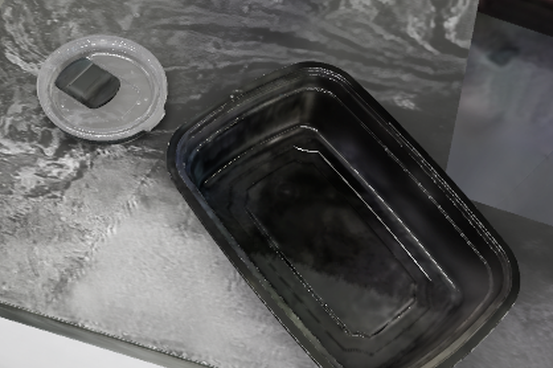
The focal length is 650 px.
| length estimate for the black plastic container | 0.228 m |
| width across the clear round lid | 0.087 m |
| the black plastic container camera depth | 0.471 m |
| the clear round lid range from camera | 0.478 m |
